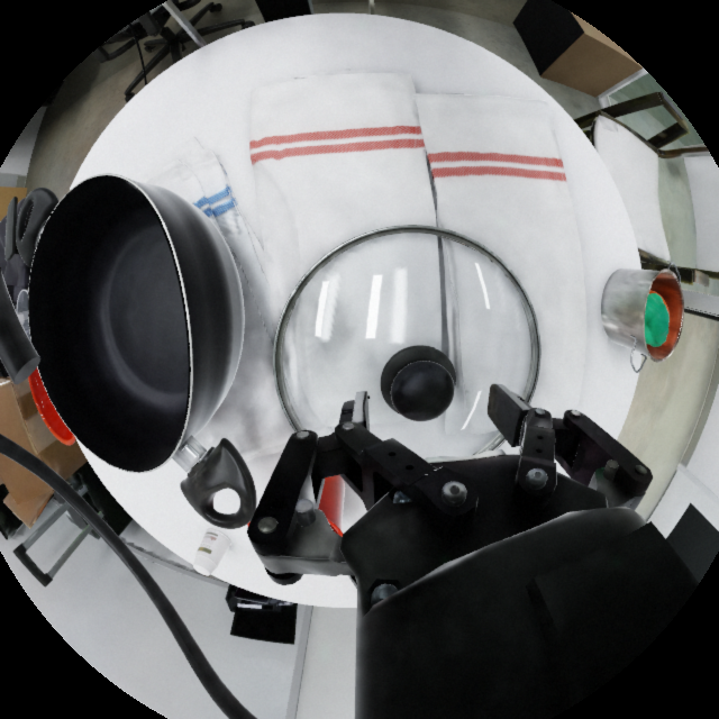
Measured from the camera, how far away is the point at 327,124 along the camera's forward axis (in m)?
0.181

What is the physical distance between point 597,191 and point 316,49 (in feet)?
1.079

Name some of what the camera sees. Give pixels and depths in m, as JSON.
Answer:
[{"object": "small silver pot", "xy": [622, 284], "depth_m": 0.185}, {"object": "black pot", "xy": [109, 292], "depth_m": 0.229}, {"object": "white towel", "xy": [367, 162], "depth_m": 0.191}, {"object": "small white bottle", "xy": [205, 558], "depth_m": 0.277}]

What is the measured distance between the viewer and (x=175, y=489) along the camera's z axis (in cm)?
31.0

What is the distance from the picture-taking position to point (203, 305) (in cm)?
14.7

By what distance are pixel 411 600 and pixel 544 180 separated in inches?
11.97

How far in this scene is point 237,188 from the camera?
205mm

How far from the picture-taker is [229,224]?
212 mm

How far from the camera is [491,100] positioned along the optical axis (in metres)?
0.160

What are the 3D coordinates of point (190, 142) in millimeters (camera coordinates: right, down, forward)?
(-170, -219, 186)

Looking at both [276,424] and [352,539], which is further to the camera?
[276,424]

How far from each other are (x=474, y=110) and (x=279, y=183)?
0.191m

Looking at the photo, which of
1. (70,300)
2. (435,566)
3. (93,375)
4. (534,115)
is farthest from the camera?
(93,375)

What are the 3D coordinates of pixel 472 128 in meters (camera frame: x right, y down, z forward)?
(0.100, -0.204, 0.175)

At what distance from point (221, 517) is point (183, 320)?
183 mm

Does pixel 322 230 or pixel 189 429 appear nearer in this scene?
pixel 189 429

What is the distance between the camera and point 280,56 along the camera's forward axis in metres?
0.158

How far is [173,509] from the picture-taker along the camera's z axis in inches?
12.82
